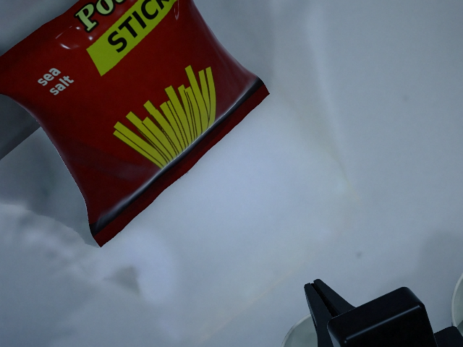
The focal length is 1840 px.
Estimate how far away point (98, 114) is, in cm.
104.1
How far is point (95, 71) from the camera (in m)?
1.03
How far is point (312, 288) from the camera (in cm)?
94.5
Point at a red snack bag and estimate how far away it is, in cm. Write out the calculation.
Position in the image: (95, 63)
Edges: (55, 148), (205, 20)
Size in pixels = sqrt((205 - 55)^2 + (148 - 20)^2) = 197 px
True size ≈ 11.4 cm
Depth = focal length * true size / size in pixels = 1840 * 11.4 / 197 = 106.5 cm
